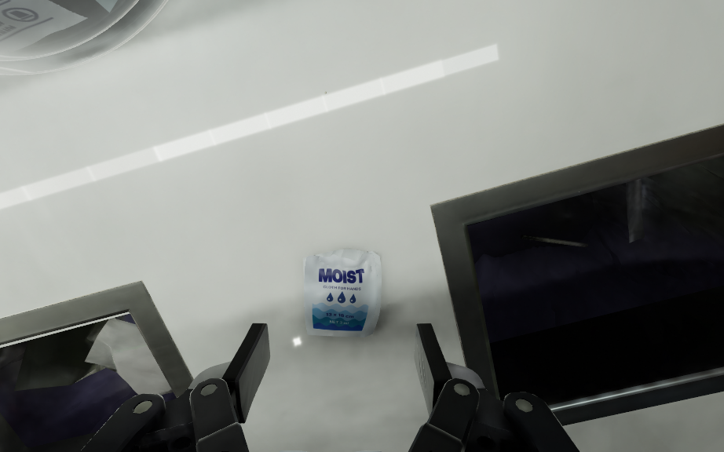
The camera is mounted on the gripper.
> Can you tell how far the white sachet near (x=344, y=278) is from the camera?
0.186 m
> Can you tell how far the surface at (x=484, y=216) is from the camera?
0.182 m
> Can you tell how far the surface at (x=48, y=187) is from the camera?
0.174 m
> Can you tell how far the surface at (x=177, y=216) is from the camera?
0.180 m
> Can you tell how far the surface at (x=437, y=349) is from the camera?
0.132 m
